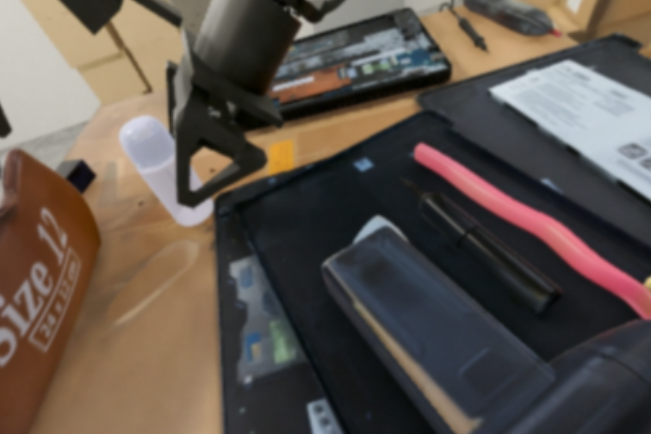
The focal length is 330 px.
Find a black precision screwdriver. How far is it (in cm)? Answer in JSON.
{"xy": [527, 278], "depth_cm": 17.3}
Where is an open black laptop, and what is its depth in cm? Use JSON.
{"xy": [392, 64], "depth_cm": 38.7}
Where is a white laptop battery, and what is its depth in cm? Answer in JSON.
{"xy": [614, 121], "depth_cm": 26.3}
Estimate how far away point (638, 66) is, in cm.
30.3
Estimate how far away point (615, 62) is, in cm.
31.4
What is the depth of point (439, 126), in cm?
29.3
